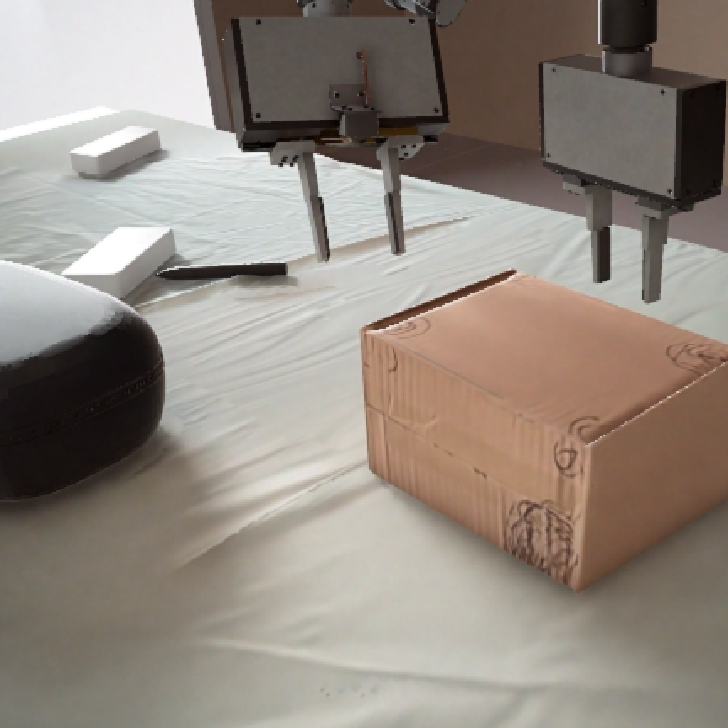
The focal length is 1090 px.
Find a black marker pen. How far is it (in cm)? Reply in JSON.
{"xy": [186, 272], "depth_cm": 110.3}
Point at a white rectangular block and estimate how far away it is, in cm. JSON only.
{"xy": [122, 253], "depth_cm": 111.8}
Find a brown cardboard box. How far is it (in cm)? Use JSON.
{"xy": [573, 415], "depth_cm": 60.4}
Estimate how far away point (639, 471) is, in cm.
61.6
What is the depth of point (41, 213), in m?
1.358
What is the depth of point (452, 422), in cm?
66.1
